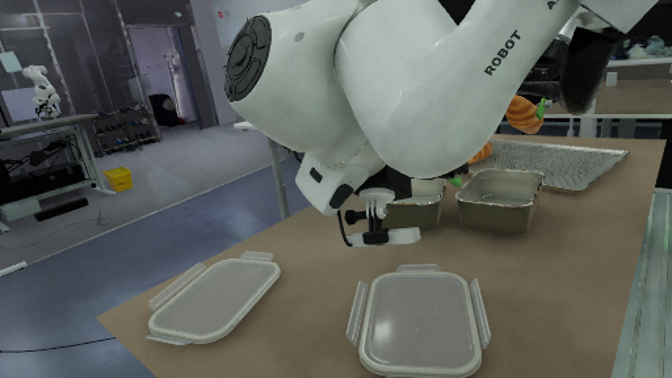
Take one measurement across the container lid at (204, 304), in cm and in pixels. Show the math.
Actual size ≈ 22.5 cm
Edge pixels: (157, 341), (270, 253)
Apparent size = √((270 - 157)² + (341 - 253)²) = 143 px
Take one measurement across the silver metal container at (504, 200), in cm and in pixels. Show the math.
Actual size ≈ 14.0 cm
Edge pixels: (455, 196), (537, 204)
Apparent size = √((537 - 455)² + (204 - 196)²) = 82 px
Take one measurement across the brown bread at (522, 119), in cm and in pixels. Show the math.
Actual size ≈ 6.3 cm
Edge pixels: (518, 129), (531, 103)
Apparent size = √((531 - 518)² + (129 - 103)²) = 29 px
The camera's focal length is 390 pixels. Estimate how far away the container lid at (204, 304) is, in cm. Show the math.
Distance from the camera = focal length · actual size / apparent size = 390 · 22.5 / 143 = 61.4 cm
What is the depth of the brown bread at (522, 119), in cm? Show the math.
Distance from the camera = focal length · actual size / apparent size = 390 · 6.3 / 29 = 84.7 cm
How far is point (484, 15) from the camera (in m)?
0.209
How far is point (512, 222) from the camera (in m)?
0.645
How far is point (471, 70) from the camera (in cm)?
22.0
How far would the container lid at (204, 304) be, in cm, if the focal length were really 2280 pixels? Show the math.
Distance from the camera = focal length · actual size / apparent size = 2280 · 22.5 / 143 = 358.7 cm
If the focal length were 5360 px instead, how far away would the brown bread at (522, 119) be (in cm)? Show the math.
Distance from the camera = focal length · actual size / apparent size = 5360 · 6.3 / 29 = 1164.4 cm
